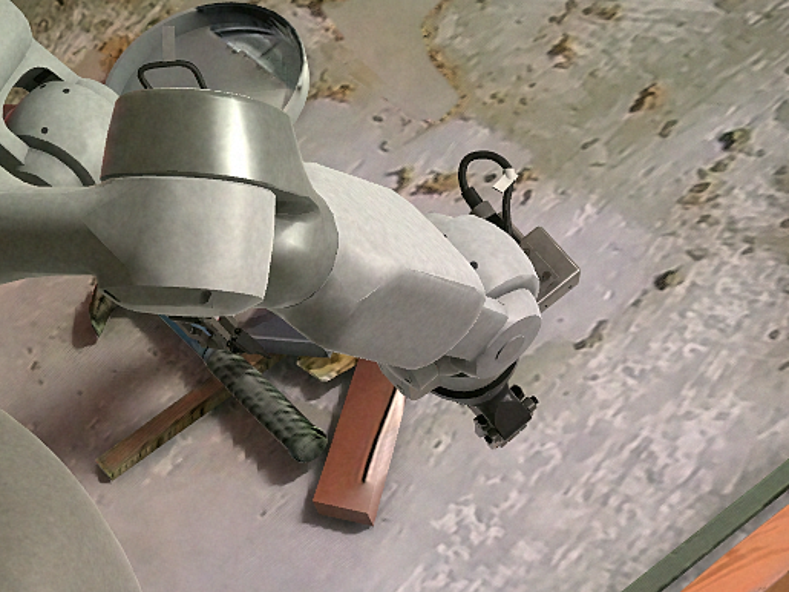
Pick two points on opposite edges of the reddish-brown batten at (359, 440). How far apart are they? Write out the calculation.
Actual size: about 4.7 cm
Endpoints: (334, 434), (393, 450)
Size in pixels = sqrt((393 - 334)^2 + (450 - 434)^2) = 61 px
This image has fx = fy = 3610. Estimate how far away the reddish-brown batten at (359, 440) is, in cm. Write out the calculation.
Depth = focal length * actual size / size in pixels = 3610 * 4.7 / 61 = 278.1 cm
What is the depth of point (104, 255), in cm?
183.8
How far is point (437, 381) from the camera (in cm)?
224.2
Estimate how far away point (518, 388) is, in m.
2.363
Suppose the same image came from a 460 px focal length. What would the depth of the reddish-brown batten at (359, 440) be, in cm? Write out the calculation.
Depth = focal length * actual size / size in pixels = 460 * 4.7 / 61 = 35.4 cm
